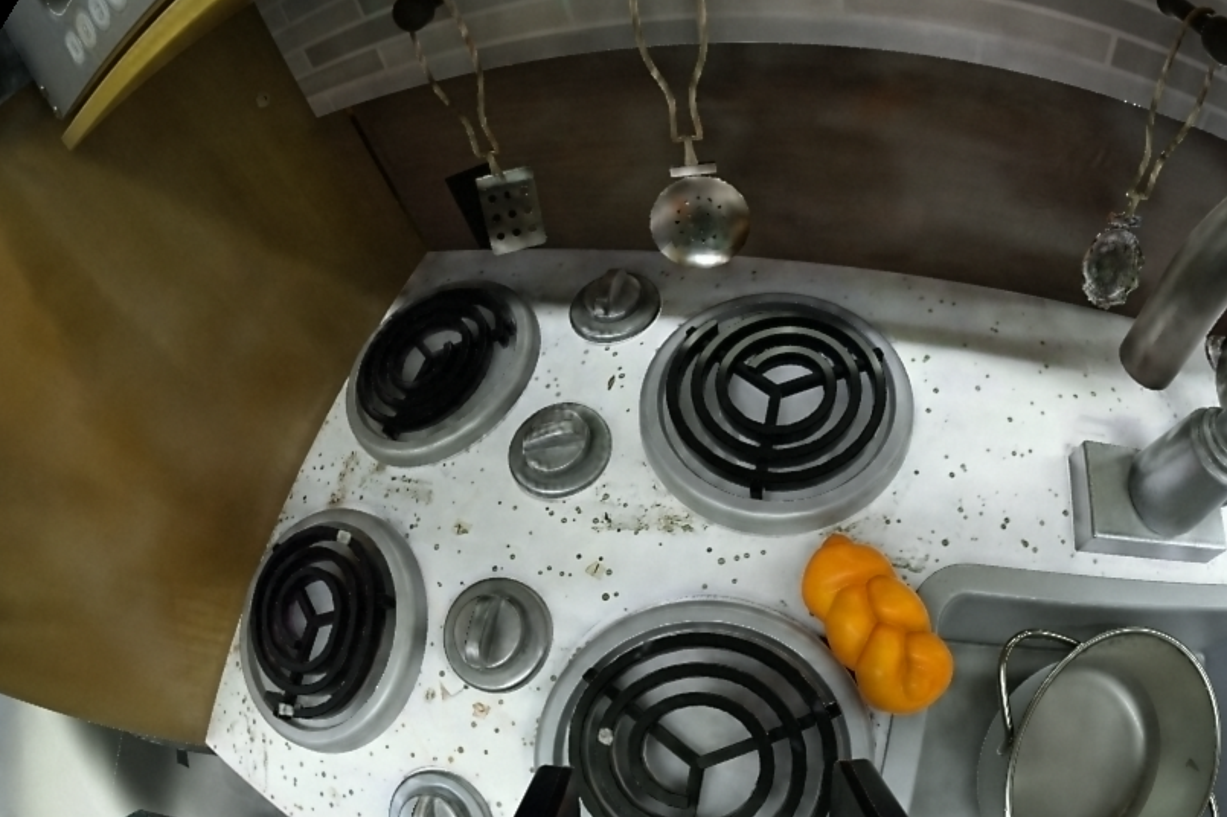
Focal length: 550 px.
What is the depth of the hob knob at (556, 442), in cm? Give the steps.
True size ≈ 3.2 cm
Opposite edges: (522, 442), (589, 442)
Size in the image = 589 - 522 = 67 px
Depth = focal length * true size / size in the image = 550 * 3.2 / 67 = 26.3 cm
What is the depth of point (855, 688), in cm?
18.4
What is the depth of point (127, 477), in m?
0.167
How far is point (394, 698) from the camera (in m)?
0.202
